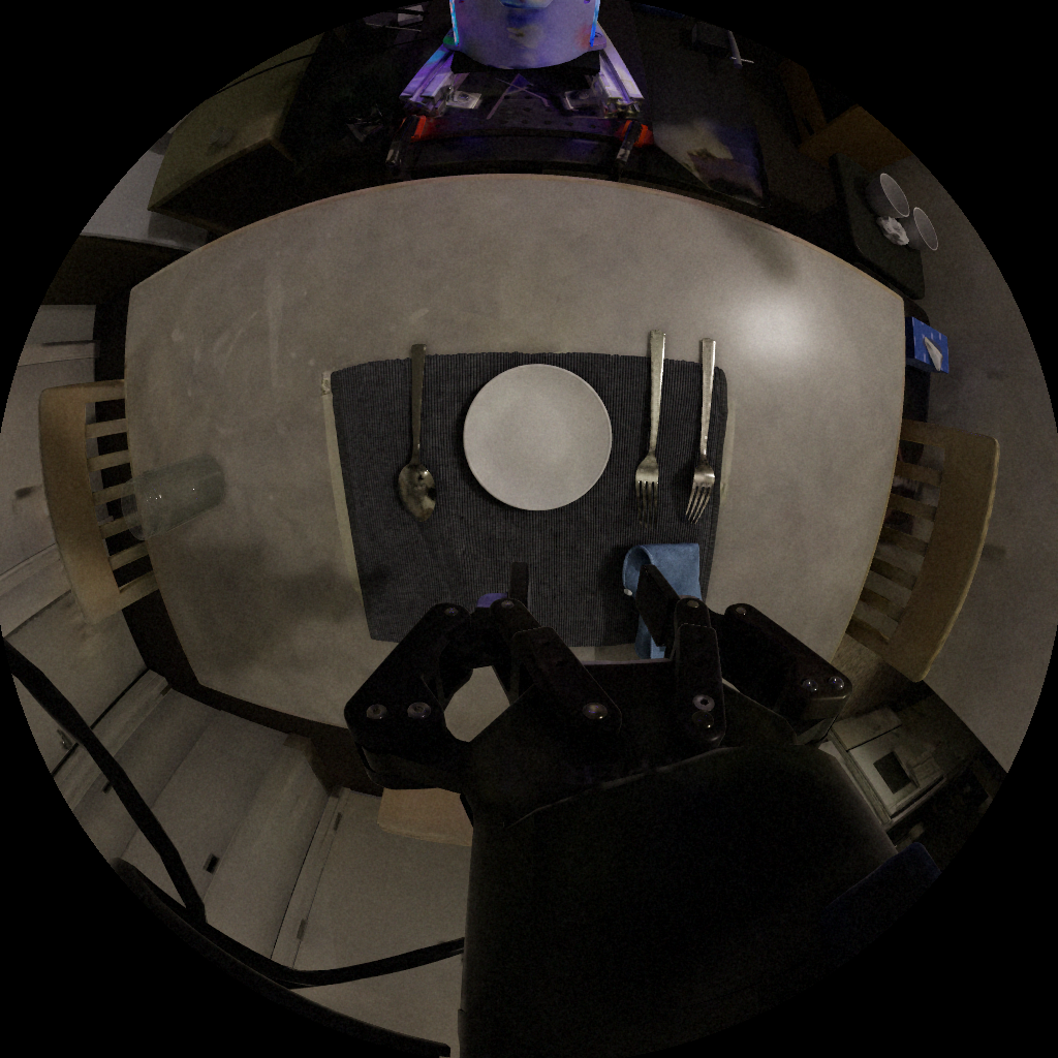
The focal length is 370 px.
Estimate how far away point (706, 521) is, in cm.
37.8
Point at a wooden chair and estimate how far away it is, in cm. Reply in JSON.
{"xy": [940, 578], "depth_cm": 32.0}
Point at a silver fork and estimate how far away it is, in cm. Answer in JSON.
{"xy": [657, 336], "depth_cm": 31.3}
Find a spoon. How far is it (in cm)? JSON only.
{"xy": [417, 500], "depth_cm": 35.3}
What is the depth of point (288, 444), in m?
0.349
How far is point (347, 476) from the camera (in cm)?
36.0
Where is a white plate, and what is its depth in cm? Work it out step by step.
Pixel: (542, 422)
Endpoints: (462, 437), (611, 437)
Size in the image = 611 - 462 = 149 px
Actual size ≈ 13.9 cm
Depth = focal length · actual size / size in the image = 370 · 13.9 / 149 = 34.5 cm
